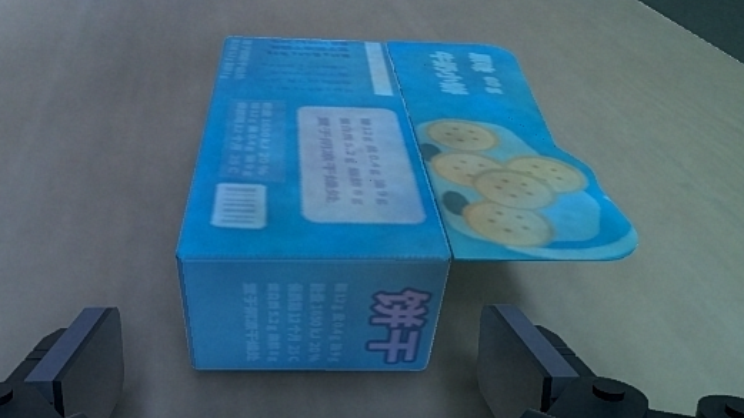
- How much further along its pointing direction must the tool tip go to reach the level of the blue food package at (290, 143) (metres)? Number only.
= 0.025
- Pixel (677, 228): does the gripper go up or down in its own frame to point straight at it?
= up
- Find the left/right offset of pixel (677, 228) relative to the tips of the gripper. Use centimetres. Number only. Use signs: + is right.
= +12.5
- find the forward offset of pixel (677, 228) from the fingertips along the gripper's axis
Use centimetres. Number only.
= 5.3
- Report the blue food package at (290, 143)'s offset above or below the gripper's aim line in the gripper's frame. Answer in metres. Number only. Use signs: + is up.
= +0.044
